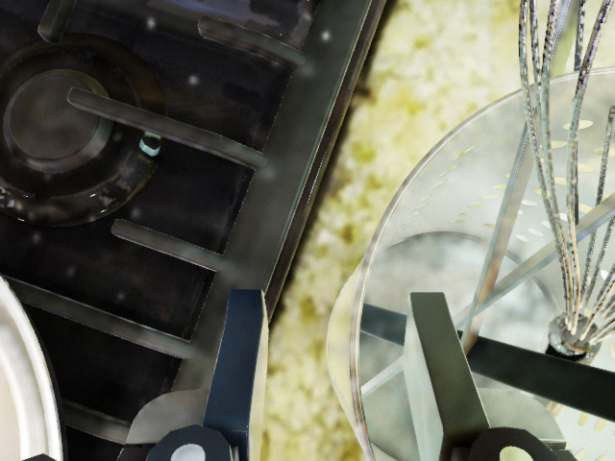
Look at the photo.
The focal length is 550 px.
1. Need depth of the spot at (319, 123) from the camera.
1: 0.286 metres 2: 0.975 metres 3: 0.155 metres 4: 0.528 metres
1: 0.286 metres
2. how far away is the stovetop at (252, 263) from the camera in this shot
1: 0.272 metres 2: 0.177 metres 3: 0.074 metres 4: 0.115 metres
1: 0.272 metres
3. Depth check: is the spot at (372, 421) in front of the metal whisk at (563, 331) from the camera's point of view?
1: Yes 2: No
2: No
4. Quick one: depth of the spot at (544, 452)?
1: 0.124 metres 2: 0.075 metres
2: 0.075 metres
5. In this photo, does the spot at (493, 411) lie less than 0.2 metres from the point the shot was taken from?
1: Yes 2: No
1: Yes
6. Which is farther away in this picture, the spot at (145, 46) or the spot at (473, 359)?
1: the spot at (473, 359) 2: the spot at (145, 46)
2: the spot at (145, 46)
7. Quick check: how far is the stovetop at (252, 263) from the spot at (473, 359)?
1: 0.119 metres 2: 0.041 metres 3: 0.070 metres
1: 0.119 metres
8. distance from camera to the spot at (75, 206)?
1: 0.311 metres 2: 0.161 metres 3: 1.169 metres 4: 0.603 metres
1: 0.311 metres
